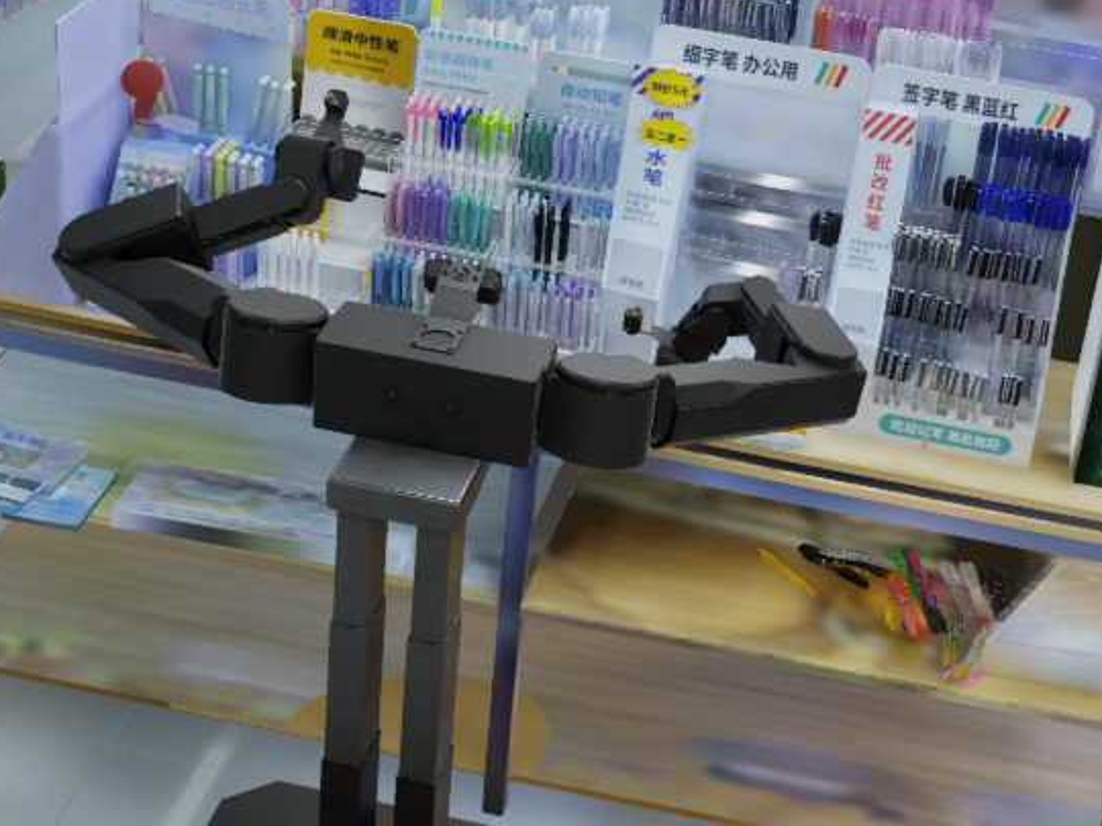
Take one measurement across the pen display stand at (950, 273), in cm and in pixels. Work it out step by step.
True size ≈ 53.3 cm
Edge pixels: (918, 448), (987, 81)
Apparent size = √((987 − 918)² + (448 − 81)²) = 373 px
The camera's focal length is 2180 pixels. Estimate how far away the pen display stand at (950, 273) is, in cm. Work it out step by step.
Distance from the camera = focal length × true size / apparent size = 2180 × 53.3 / 373 = 311.5 cm
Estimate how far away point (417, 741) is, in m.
2.619
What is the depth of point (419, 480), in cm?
247.6
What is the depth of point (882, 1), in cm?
316.2
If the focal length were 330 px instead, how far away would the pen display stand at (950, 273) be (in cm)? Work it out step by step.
Distance from the camera = focal length × true size / apparent size = 330 × 53.3 / 373 = 47.2 cm
